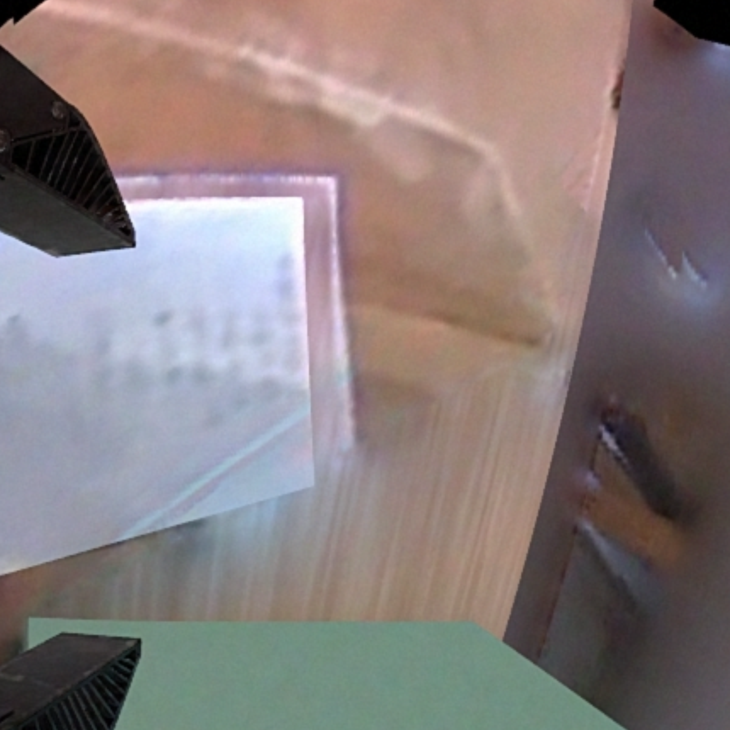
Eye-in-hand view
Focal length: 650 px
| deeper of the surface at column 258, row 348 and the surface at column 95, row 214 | surface at column 258, row 348 |
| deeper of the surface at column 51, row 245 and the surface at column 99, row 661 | surface at column 51, row 245 |
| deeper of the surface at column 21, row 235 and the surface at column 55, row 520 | surface at column 55, row 520 |
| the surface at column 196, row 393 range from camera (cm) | 26.3 |
